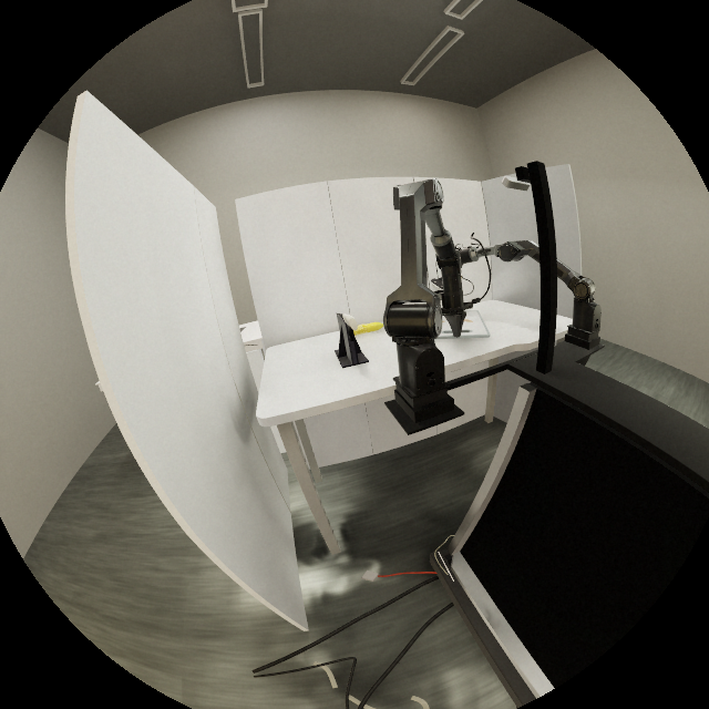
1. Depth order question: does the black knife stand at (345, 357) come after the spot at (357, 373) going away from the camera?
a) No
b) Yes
b
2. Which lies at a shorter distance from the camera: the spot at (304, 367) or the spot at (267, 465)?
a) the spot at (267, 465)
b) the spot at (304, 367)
b
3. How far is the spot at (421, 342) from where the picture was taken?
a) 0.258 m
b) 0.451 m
b
